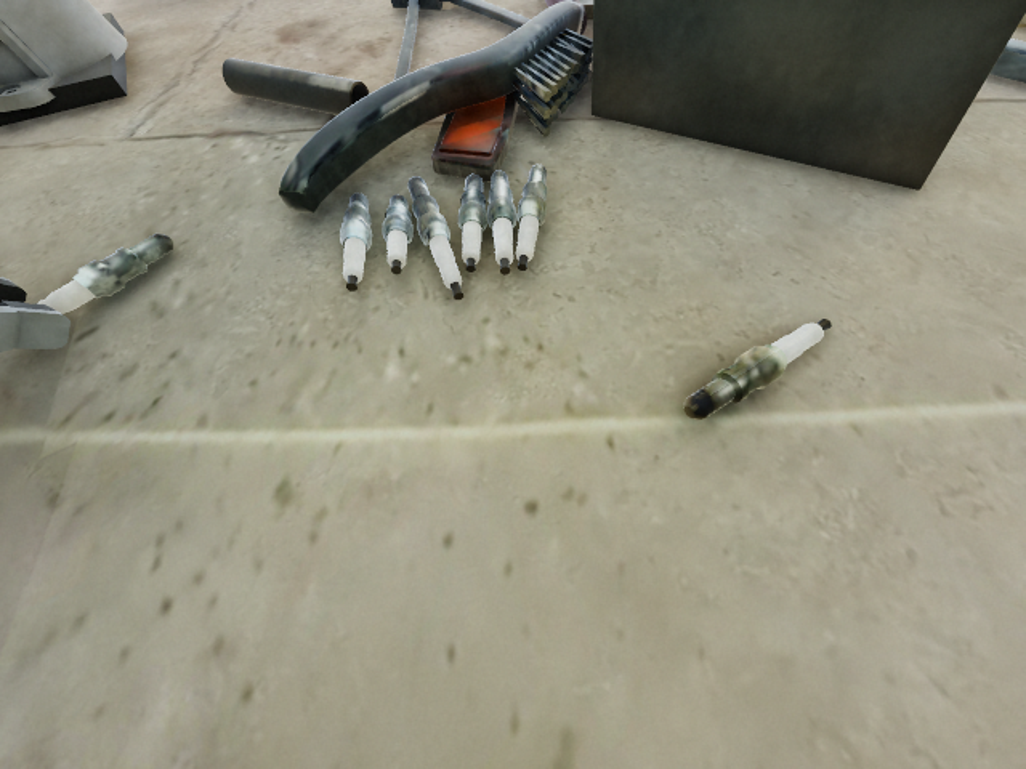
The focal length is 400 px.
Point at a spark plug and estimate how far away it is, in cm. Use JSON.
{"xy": [132, 265], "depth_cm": 22.3}
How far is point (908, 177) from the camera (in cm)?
24.5
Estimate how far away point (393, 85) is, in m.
0.265
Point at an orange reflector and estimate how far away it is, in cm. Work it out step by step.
Position in the image: (478, 127)
Edge pixels: (442, 124), (511, 139)
Size in the image = sqrt((511 - 442)^2 + (139 - 124)^2) = 71 px
True size: about 5.2 cm
Depth = focal length * true size / size in the image = 400 * 5.2 / 71 = 29.3 cm
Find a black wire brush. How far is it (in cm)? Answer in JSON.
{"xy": [435, 90], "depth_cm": 26.8}
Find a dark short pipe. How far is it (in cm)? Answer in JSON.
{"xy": [305, 93], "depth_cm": 30.7}
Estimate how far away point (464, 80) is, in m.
0.272
